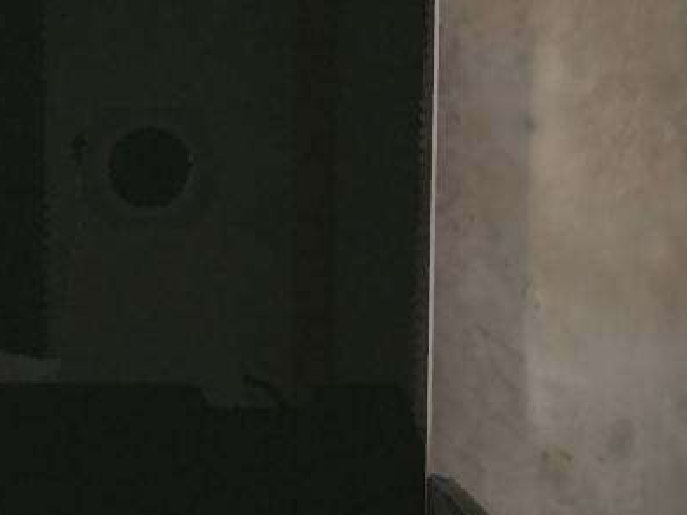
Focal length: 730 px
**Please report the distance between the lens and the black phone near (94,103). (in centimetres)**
8.6 centimeters

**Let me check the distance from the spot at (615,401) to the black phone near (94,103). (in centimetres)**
11.1 centimeters

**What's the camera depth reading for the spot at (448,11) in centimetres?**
14.0 centimeters

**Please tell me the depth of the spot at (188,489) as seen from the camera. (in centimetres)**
9.6 centimeters

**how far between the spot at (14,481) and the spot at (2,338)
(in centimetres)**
1.9 centimeters

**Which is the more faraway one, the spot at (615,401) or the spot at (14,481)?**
the spot at (615,401)

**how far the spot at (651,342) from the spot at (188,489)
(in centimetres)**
9.5 centimeters

